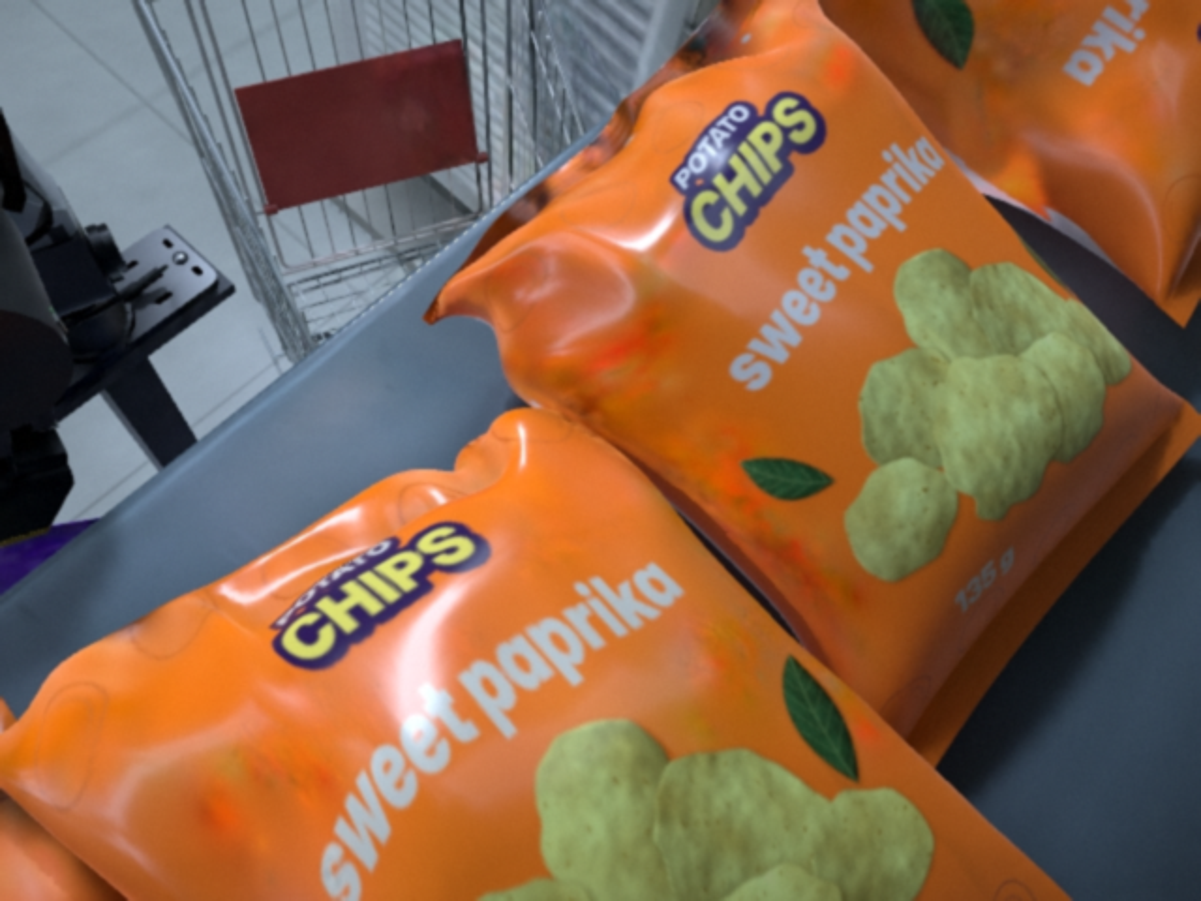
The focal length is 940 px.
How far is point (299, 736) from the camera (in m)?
0.233
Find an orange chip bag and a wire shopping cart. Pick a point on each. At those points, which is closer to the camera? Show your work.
Orange chip bag: pixel (929, 511), depth ≈ 29.1 cm
Wire shopping cart: pixel (310, 149), depth ≈ 114.2 cm
Depths: 29.1 < 114.2
Closer: orange chip bag
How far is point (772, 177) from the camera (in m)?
0.309
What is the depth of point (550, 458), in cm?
30.0
